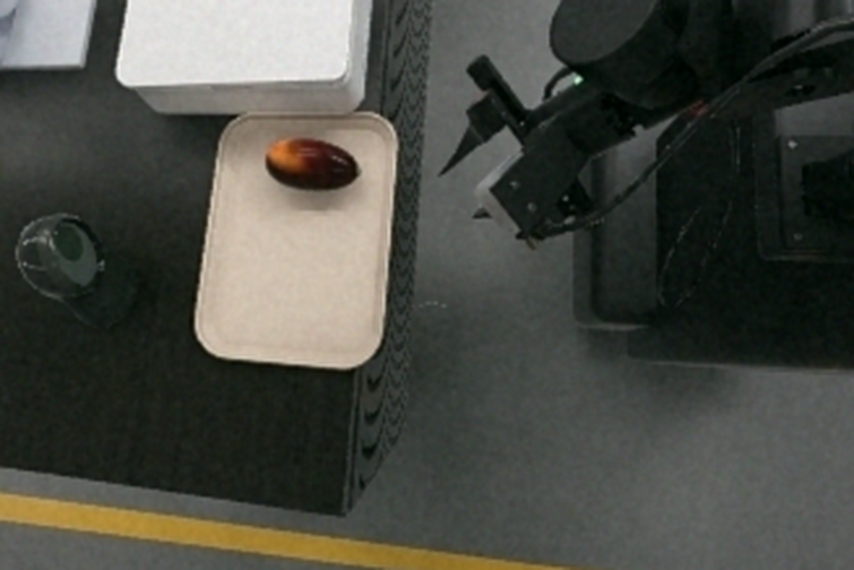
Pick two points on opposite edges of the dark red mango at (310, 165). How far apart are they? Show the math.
Actual span ≈ 11.8 cm
Endpoints: (265, 165), (358, 165)
Apparent span = 358 - 265 = 93 px
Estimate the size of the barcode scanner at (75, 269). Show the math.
Actual span ≈ 17.0 cm
Endpoints: (29, 226), (124, 315)
Apparent span = √((124 - 29)² + (315 - 226)²) = 130 px
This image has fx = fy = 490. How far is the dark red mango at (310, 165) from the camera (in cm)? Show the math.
Depth = focal length × actual span / apparent span = 490 × 11.8 / 93 = 62.2 cm
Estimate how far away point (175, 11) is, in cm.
62.0
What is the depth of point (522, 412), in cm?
141.4
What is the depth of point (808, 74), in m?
0.253
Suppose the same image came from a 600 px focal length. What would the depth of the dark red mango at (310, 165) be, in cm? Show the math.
Depth = focal length × actual span / apparent span = 600 × 11.8 / 93 = 76.1 cm
